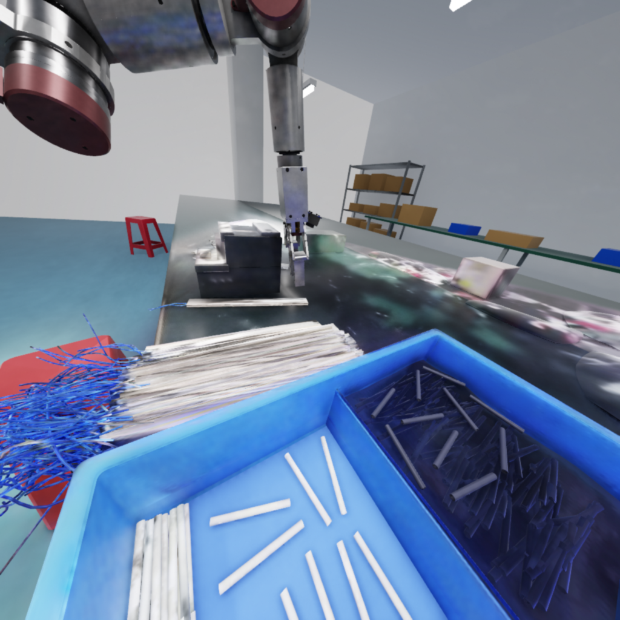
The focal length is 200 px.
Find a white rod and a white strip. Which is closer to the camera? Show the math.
White rod: at (249, 513), depth ≈ 16.1 cm
White strip: at (291, 301), depth ≈ 48.4 cm
Compare the depths: 16.1 < 48.4
Closer to the camera: white rod
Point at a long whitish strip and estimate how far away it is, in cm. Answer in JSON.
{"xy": [194, 382], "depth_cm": 21.0}
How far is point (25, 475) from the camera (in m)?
0.154
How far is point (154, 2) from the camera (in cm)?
20.2
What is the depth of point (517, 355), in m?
0.413
